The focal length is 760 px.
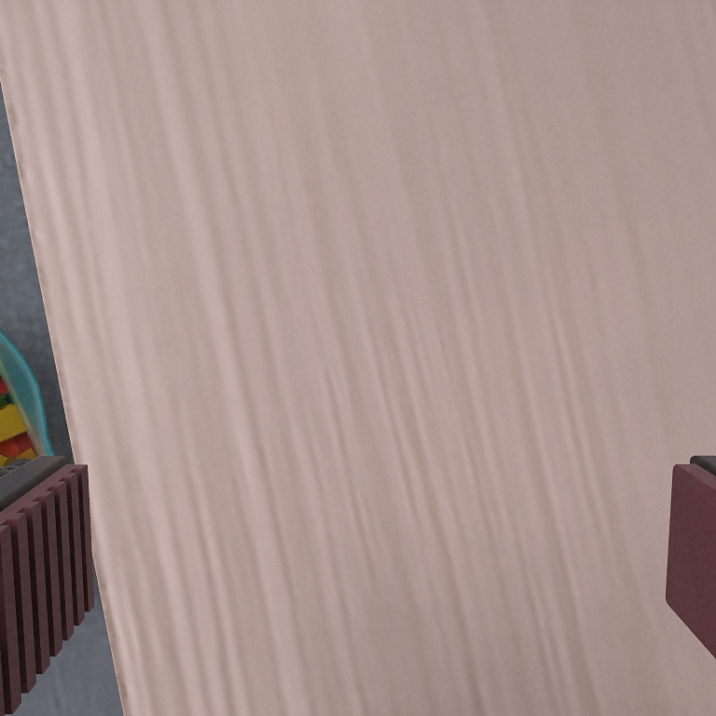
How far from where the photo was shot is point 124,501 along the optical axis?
25.7cm

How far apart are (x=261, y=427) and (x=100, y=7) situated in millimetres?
164

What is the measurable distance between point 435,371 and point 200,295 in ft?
0.32

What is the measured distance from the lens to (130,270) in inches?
10.59

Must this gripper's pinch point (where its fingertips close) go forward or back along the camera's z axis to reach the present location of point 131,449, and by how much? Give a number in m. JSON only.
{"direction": "forward", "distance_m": 0.137}

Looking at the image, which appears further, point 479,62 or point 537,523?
point 479,62

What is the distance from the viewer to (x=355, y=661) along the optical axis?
27.7 centimetres

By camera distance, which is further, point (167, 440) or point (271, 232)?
point (271, 232)

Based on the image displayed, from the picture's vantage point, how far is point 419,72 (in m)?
0.32

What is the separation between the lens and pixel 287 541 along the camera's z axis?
275 millimetres

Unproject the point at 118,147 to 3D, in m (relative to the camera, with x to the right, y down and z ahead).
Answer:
(-0.086, -0.075, 0.274)

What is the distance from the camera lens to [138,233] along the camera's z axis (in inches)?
10.70

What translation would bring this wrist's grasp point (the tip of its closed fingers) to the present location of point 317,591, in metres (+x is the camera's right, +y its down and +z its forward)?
(-0.018, 0.061, 0.152)

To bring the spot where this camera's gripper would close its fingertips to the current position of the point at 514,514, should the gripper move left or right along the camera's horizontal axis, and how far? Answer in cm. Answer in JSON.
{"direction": "right", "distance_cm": 6.0}

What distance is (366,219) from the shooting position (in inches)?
11.98

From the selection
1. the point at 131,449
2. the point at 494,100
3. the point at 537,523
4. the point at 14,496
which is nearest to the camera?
the point at 14,496

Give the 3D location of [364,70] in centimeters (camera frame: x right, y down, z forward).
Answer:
(0.3, -11.8, 31.4)

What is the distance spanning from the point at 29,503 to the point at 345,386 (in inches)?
7.97

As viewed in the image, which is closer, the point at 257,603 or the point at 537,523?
the point at 257,603

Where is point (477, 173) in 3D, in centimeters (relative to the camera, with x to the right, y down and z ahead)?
(5.1, -7.9, 32.6)

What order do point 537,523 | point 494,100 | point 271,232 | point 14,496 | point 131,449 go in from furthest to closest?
point 494,100 > point 537,523 > point 271,232 > point 131,449 > point 14,496

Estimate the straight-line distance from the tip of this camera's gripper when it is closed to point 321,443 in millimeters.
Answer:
162

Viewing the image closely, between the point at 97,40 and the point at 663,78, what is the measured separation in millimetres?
262

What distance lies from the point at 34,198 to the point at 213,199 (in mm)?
61

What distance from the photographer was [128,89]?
0.912 ft

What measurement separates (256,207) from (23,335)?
2.495ft

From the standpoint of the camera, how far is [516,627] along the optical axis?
30.2cm
